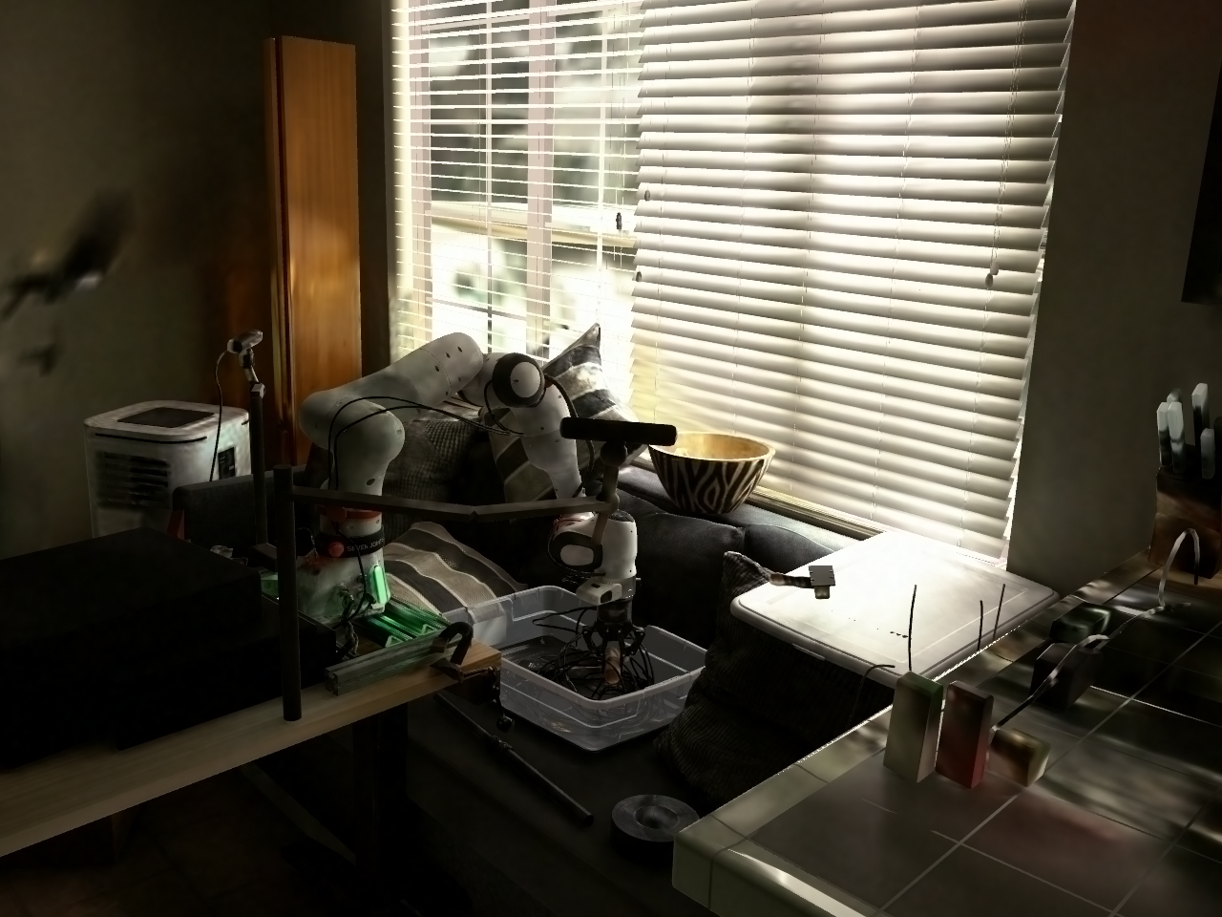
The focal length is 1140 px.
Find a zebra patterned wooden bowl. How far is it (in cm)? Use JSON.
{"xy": [723, 480], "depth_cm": 264.0}
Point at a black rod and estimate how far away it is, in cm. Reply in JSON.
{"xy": [495, 742], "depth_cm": 224.0}
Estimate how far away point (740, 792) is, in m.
2.010
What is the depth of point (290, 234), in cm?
363.7
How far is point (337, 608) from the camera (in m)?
2.059
